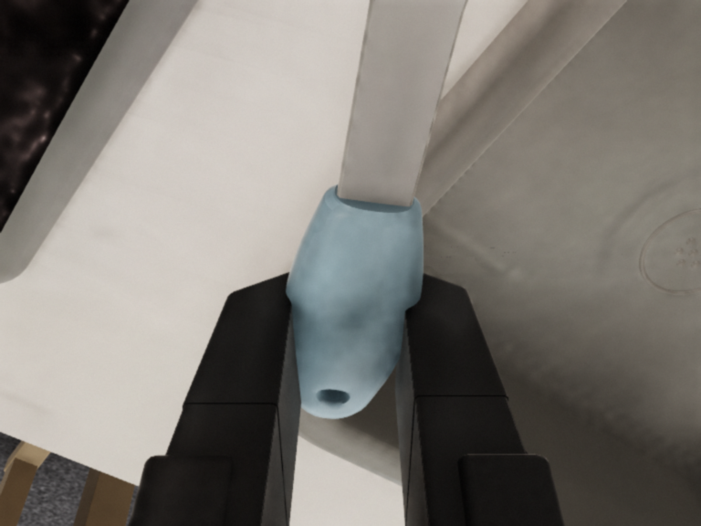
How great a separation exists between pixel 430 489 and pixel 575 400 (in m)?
0.22

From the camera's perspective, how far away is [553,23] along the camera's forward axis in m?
0.14

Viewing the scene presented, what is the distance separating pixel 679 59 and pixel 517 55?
3.62 inches

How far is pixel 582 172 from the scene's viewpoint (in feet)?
0.78

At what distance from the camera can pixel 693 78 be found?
8.63 inches

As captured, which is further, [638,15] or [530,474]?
[638,15]

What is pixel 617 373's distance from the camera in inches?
11.33

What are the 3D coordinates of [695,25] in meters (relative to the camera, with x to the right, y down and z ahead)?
(0.092, -0.063, 0.210)

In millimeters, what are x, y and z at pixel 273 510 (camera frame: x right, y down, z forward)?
(-9, 29, 94)

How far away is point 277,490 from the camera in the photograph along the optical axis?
3.88 inches

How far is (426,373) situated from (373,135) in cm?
3.1

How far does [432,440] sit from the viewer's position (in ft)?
0.30

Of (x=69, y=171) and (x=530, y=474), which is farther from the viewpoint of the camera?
(x=69, y=171)

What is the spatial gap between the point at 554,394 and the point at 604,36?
13.3 centimetres

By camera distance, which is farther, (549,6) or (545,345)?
(545,345)

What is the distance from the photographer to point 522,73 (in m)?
0.15

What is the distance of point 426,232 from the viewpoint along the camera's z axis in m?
0.25
